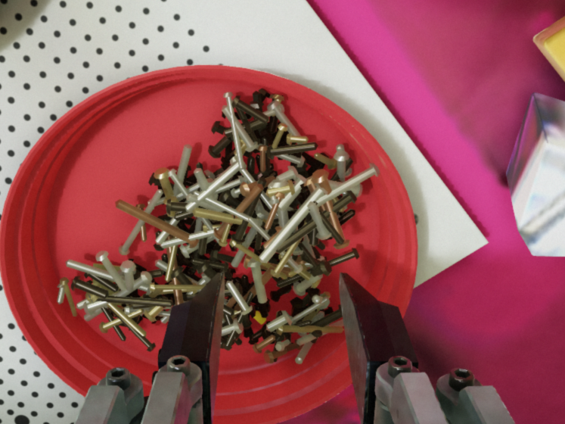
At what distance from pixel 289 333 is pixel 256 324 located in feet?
0.051

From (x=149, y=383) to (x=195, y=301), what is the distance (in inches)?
3.32

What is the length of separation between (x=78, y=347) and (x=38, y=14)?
116 millimetres

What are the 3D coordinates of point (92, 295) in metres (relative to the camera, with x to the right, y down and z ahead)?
(-0.067, 0.030, 0.238)

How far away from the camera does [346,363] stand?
24.3 centimetres

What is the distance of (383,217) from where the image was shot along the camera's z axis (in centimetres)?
23.6

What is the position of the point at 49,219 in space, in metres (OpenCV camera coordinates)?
(-0.083, 0.003, 0.238)

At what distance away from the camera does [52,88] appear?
224mm

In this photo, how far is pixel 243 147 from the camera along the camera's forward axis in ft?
0.725

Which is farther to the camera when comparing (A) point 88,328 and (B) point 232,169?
(A) point 88,328

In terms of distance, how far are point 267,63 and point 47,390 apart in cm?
15.6

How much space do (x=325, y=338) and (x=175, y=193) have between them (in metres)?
0.081

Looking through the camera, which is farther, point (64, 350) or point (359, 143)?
point (64, 350)

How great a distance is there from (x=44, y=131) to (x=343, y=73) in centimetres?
10.3

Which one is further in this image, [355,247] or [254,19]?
[355,247]

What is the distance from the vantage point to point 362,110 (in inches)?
9.06

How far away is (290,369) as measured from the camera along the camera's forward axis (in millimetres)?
257

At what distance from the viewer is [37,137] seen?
23.0 centimetres

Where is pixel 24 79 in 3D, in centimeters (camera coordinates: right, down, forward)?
(-8.6, -4.4, 22.3)

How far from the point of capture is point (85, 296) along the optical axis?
239mm

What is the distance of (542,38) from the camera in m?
0.220
